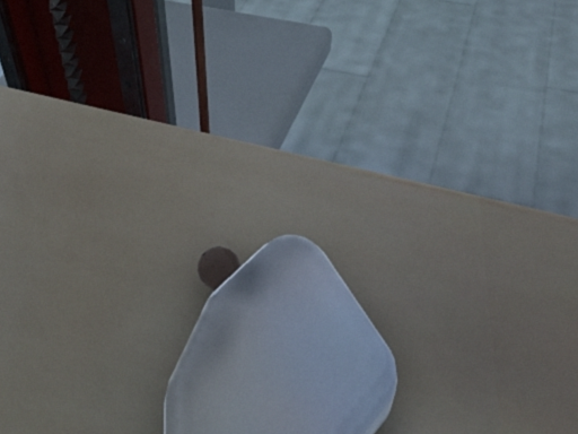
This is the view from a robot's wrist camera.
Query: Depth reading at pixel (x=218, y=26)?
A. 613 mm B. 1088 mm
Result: B.
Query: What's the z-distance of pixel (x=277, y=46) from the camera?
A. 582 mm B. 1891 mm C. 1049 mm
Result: C.
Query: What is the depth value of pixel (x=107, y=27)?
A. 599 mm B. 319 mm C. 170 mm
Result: A.
